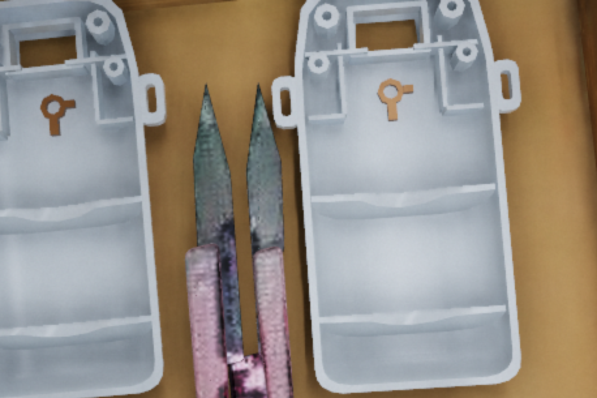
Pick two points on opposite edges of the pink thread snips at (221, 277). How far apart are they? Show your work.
Physical size ≈ 2.1 cm
Endpoints: (186, 280), (283, 274)
Apparent size = √((283 - 186)² + (280 - 274)²) = 97 px
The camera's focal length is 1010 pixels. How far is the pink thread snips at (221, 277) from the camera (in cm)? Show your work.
Depth = focal length × physical size / apparent size = 1010 × 2.1 / 97 = 21.9 cm
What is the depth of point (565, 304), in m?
0.223
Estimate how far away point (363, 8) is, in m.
0.222
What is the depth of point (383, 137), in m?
0.226
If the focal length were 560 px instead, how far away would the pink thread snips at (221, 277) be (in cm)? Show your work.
Depth = focal length × physical size / apparent size = 560 × 2.1 / 97 = 12.1 cm
